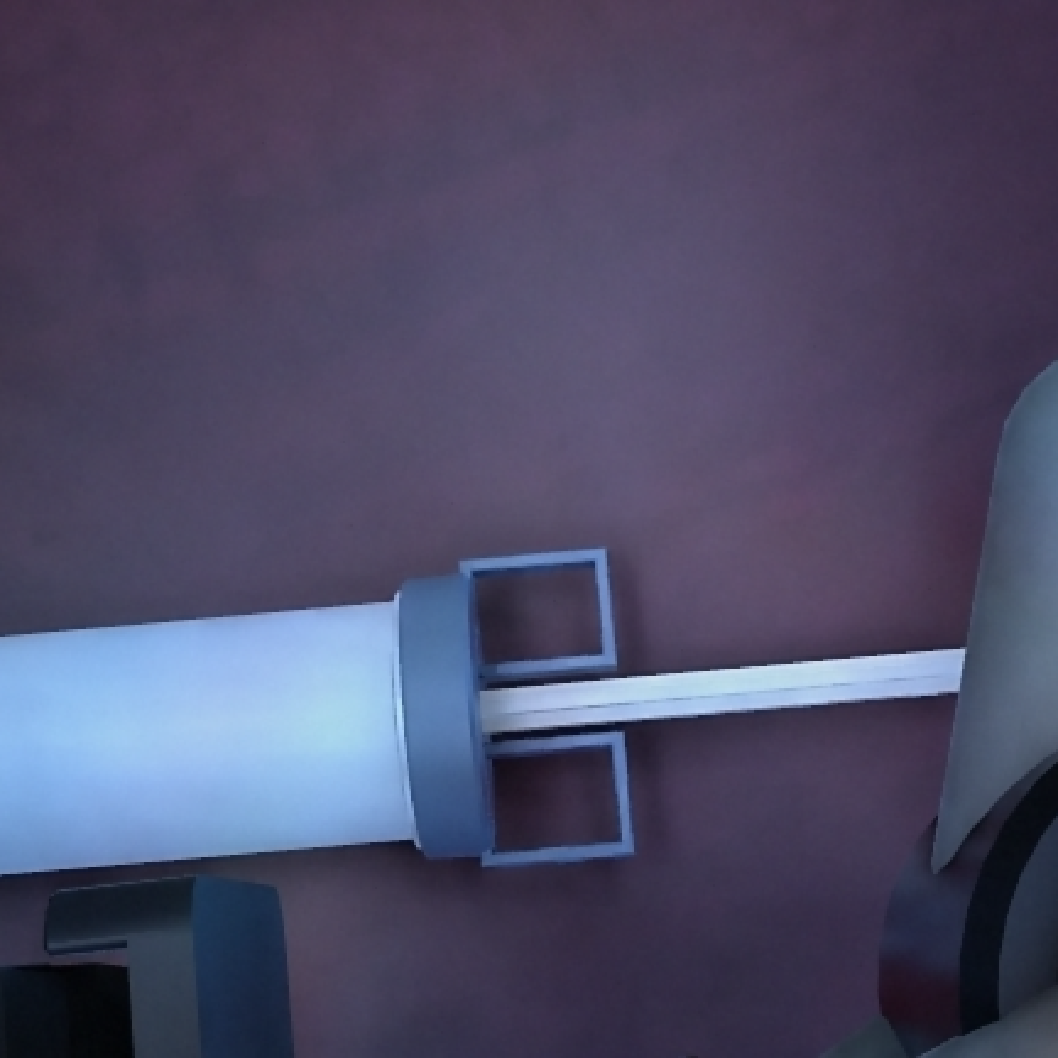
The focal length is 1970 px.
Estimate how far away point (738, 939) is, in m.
0.383
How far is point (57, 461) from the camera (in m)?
0.400
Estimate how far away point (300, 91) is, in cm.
41.5
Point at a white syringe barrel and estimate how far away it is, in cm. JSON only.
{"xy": [172, 753], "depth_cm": 34.3}
